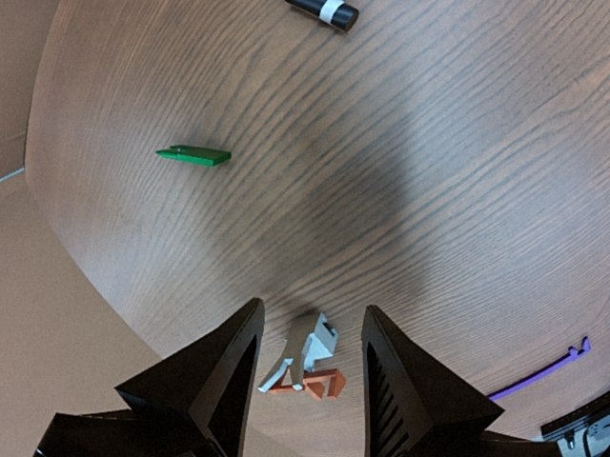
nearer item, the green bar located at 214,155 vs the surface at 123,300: green bar located at 214,155
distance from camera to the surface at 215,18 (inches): 5
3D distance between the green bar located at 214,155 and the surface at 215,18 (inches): 3
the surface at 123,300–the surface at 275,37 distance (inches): 13
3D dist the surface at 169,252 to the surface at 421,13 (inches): 10
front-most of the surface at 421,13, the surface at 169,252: surface at 421,13
